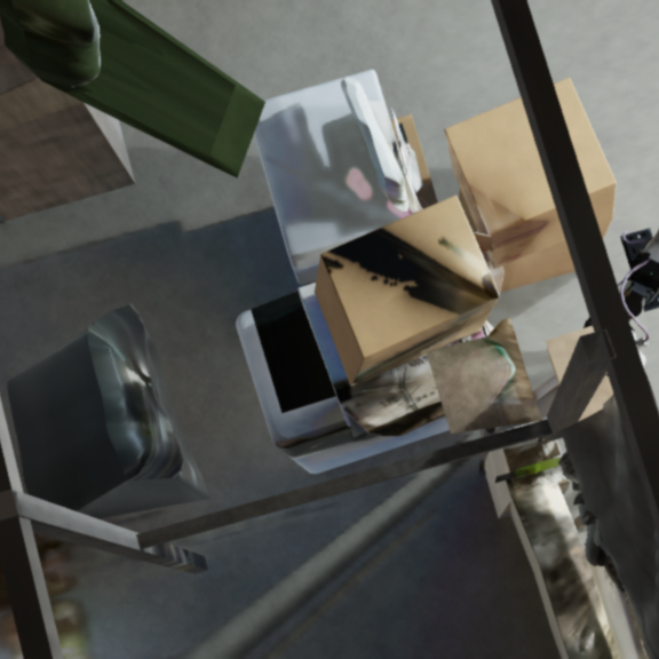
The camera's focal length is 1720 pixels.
For the log: distance between the cardboard sheet at (492,381) and the cardboard box at (396,276) (meters)? Answer in JSON.
Answer: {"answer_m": 0.37}
I need the width of the cardboard sheet at (492,381). Answer in meters. Answer in JSON.
Answer: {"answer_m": 0.23}
What's the camera's distance to the cardboard box at (396,276) (meters)? Answer in JSON.
Answer: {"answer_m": 4.31}
How far does the camera sit from the cardboard sheet at (492,381) (meters)? Answer in JSON.
Answer: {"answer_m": 4.37}
